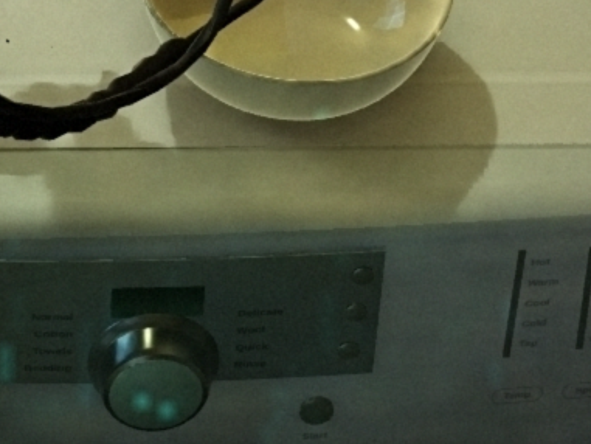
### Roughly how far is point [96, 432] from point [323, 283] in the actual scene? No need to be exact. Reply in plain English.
The real-world distance between point [96, 432] and point [323, 283] is approximately 13cm.

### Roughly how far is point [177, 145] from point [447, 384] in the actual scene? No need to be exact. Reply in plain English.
The real-world distance between point [177, 145] and point [447, 384] is approximately 17cm.

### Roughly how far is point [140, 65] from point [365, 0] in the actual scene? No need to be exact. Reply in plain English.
The real-world distance between point [140, 65] and point [365, 0] is approximately 33cm.

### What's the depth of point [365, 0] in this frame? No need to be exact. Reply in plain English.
From where the picture was taken, point [365, 0] is about 152cm away.

